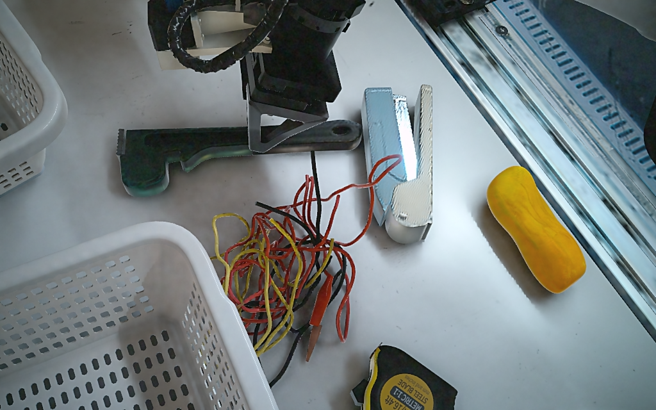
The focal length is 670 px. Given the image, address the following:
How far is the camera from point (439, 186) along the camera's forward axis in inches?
24.68

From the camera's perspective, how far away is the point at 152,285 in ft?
1.691

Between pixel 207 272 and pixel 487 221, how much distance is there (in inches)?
10.84

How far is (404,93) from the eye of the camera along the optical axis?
2.206 ft

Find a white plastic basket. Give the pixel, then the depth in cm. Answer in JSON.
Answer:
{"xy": [176, 275], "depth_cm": 50.2}

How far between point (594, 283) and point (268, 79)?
33.6 cm

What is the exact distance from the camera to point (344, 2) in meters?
0.482

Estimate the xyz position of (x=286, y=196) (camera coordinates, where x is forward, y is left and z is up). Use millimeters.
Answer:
(614, 38, 8)

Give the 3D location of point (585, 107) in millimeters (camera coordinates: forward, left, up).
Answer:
(674, -259, 98)

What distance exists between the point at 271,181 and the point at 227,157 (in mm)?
49

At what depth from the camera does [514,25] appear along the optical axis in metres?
0.717

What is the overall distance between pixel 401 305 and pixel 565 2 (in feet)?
1.312

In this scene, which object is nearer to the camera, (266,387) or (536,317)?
(266,387)

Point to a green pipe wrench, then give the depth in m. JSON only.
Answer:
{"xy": [159, 146], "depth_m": 0.606}

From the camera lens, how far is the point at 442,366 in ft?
1.809

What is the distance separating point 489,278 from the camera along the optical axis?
1.931ft

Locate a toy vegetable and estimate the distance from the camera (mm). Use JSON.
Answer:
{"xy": [565, 257], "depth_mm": 550}

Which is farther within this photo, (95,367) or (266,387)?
(95,367)

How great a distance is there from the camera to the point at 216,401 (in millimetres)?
498

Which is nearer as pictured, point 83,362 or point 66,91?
point 83,362
